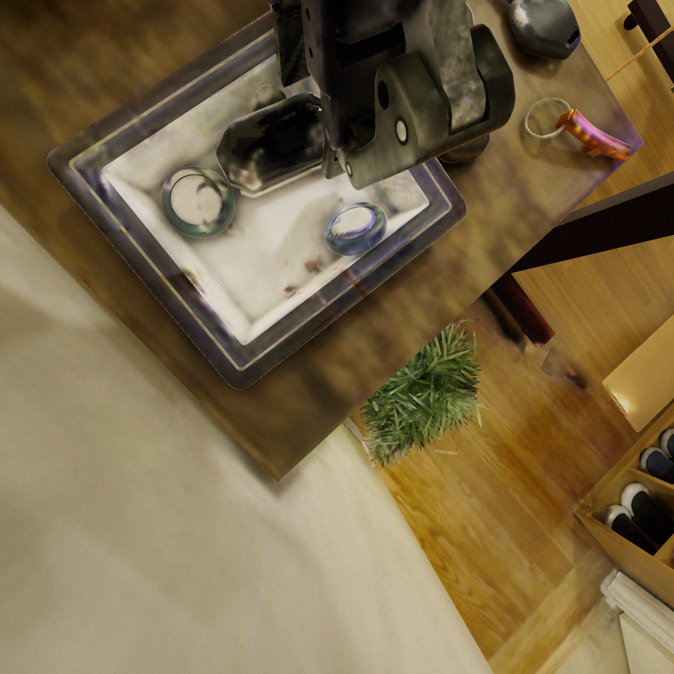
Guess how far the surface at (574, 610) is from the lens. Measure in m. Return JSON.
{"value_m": 1.127}
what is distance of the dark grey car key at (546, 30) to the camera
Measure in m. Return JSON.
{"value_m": 0.185}
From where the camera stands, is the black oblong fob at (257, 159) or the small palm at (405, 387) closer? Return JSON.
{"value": "black oblong fob"}
